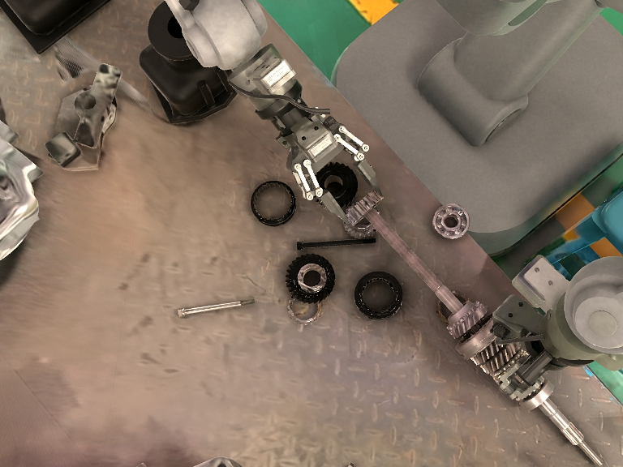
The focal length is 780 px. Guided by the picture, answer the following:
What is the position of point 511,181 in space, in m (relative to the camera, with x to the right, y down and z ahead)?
(0.416, -0.109, 1.622)

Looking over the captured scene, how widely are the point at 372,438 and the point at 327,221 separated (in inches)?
12.36

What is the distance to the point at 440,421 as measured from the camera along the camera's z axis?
1066mm

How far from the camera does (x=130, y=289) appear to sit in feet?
3.763

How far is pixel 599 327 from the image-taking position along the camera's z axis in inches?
29.18

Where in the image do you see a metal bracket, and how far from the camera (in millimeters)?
[90,122], 1158 millimeters

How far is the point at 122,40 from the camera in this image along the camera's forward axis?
1246 mm

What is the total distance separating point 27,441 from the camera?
1.107 m

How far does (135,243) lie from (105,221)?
0.059m

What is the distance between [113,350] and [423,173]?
0.793m

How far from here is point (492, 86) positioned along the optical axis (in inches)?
61.37

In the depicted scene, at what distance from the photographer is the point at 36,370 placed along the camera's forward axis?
1.130 meters

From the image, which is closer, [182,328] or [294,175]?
[294,175]

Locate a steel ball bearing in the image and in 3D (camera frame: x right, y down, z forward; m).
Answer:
(441, 232), at (0.186, -0.002, 1.112)

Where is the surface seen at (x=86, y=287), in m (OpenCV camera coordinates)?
(-0.333, 0.080, 1.153)

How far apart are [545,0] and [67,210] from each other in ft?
2.514

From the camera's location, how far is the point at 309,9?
2.043 meters

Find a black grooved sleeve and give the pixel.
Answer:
(397,286)

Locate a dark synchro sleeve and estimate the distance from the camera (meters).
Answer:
[264, 185], 1.145 meters

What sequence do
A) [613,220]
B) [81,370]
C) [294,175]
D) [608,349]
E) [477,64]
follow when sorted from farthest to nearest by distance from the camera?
[477,64] → [613,220] → [81,370] → [294,175] → [608,349]

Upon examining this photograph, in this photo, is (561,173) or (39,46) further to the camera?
(561,173)
